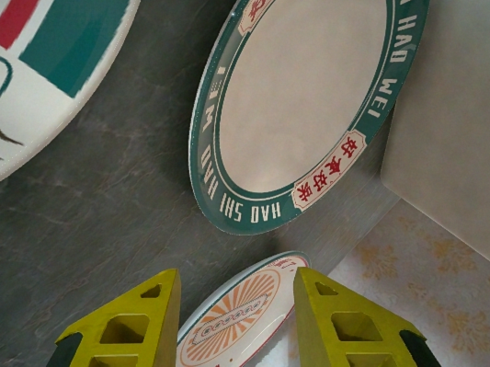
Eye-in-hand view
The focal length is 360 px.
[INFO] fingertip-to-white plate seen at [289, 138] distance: 12 cm.
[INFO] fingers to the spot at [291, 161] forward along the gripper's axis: 11 cm.
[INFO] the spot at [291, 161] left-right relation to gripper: Right.
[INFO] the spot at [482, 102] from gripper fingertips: 22 cm.
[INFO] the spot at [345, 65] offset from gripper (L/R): Right 7 cm.
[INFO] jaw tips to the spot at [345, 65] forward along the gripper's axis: 14 cm.
